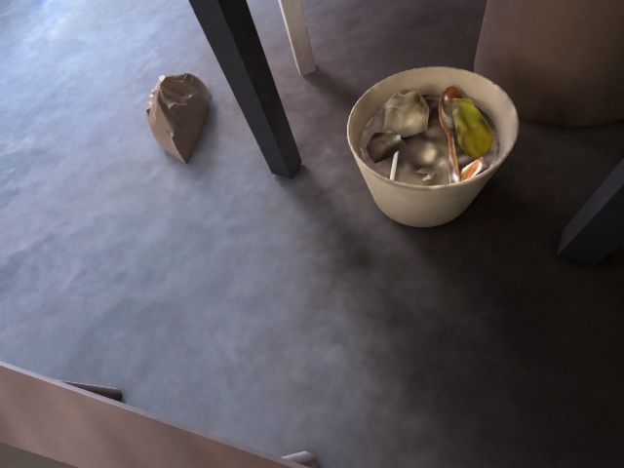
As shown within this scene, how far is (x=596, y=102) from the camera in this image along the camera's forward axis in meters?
0.53

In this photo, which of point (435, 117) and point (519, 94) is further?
point (519, 94)

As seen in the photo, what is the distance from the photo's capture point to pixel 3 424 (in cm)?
26.2

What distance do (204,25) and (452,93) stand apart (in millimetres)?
341

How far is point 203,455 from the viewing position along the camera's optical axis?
22.5 centimetres

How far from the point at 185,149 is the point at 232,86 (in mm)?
270

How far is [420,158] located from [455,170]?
5.4 cm

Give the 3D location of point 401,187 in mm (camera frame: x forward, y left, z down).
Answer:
(427, -108, -56)

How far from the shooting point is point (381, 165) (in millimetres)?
488

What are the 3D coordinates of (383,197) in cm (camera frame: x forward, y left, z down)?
(49.1, -10.0, -5.1)

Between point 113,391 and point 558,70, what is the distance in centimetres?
78.0

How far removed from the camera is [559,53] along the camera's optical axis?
0.49m

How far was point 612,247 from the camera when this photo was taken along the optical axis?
1.368 ft

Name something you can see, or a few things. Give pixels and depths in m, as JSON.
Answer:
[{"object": "waste bin", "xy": [495, 100], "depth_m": 0.472}, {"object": "dark food scrap", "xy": [384, 140], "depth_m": 0.494}, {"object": "bag", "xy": [166, 118], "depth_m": 0.682}, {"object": "spoon", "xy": [449, 125], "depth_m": 0.495}, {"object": "yellow peelings", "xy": [479, 134], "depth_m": 0.461}, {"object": "pale beige chunk", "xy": [410, 113], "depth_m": 0.491}]

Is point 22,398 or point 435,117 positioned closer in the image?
point 22,398

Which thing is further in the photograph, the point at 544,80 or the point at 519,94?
the point at 519,94

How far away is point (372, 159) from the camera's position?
1.612 feet

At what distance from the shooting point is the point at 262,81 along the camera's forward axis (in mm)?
477
